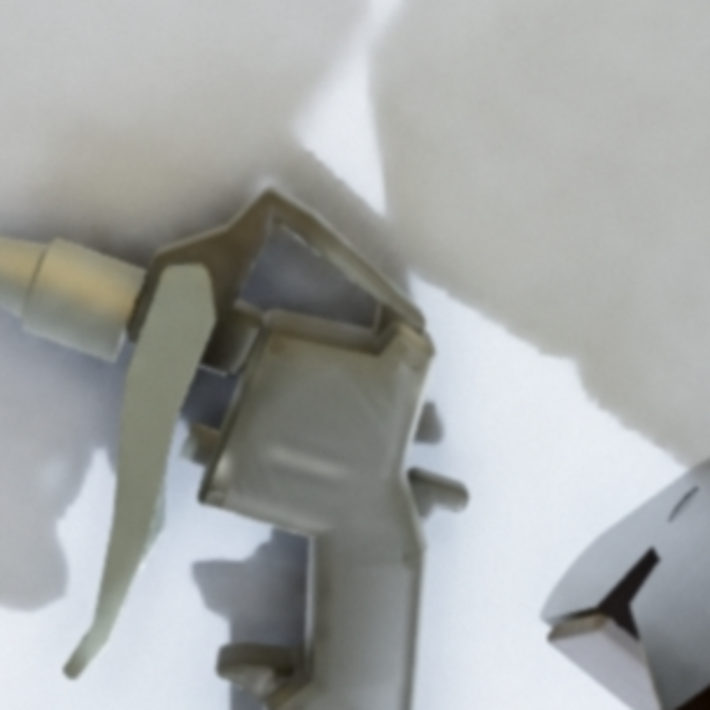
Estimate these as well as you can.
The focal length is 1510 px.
Tell me the distance from the viewpoint to pixel <538, 171>.
(1) 6cm
(2) 12cm
(3) 24cm
(3) 24cm
In this picture, how far from the camera is pixel <364, 161>?
(1) 24cm
(2) 45cm
(1) 24cm
How far does pixel <548, 373> lie from the point of view of this shot?
(1) 24cm
(2) 40cm
(3) 15cm
(1) 24cm
Report the depth value at pixel <541, 632>.
(1) 66cm
(2) 41cm
(3) 25cm
(4) 16cm
(3) 25cm
Roughly how far is pixel <541, 632> from pixel <548, 373> in the actual scene?
(1) 9cm
(2) 18cm
(3) 4cm
(3) 4cm
